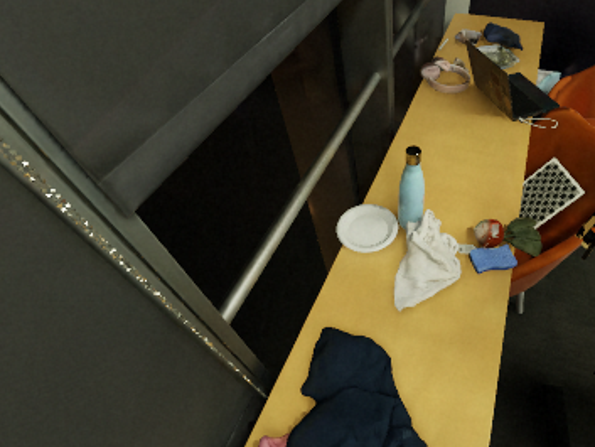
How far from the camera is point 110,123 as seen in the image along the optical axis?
442 millimetres

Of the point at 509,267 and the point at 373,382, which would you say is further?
the point at 509,267

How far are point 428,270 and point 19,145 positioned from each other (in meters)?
0.75

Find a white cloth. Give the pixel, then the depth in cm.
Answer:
(422, 258), 87.8 cm

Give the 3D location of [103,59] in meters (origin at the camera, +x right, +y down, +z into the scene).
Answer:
(-0.168, -0.155, 0.422)

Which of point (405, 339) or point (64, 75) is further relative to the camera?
point (405, 339)

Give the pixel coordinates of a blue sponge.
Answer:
(493, 255)

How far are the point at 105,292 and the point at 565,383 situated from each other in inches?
62.66

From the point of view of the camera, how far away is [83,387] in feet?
1.63

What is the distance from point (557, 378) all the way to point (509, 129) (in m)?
1.02

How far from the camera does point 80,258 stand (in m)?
0.46

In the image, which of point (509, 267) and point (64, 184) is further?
point (509, 267)

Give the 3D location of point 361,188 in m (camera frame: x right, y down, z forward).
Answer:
(0.336, -0.163, 1.717)

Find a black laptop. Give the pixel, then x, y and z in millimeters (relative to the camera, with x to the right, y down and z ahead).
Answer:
[519,90], at (890, -527, 1295)

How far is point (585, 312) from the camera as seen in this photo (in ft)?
4.55

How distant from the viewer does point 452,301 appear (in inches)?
33.17

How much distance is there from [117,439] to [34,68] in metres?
0.45

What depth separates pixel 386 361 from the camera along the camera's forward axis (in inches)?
31.21

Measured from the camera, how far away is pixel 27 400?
0.45 m

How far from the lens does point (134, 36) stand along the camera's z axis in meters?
0.44
